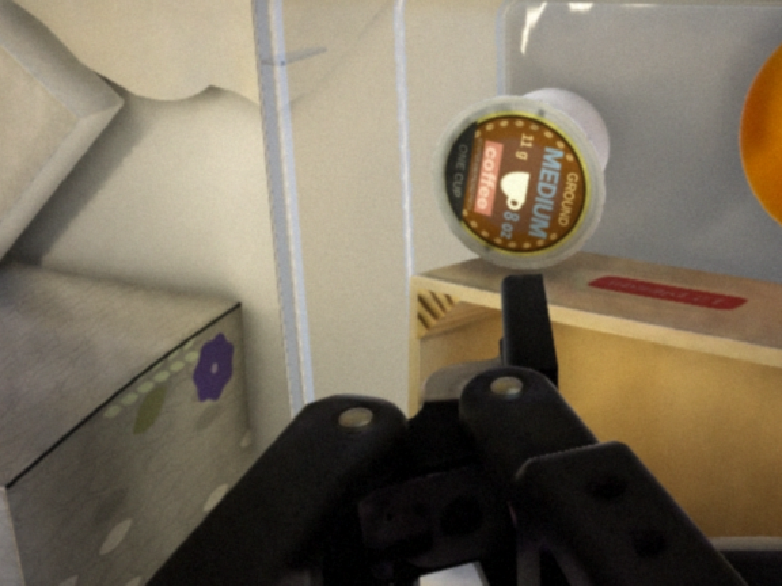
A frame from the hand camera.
What is the distance that the fingertips are from the coffee pod?
Answer:
112 millimeters
What is the depth gap between the gripper fingertips and pixel (182,33), along the approach direction only?
Answer:
183 millimeters
Does pixel (182,33) lie left or right of the jaws?
Answer:
left
Looking at the gripper, is pixel (40,460) off to its left or its right?
Answer:
left
sideways move needed to align with pixel (33,445)?
Answer:
168 millimeters to the left
To point my fingers straight at pixel (182,33), up or down in my image?
Answer:
up
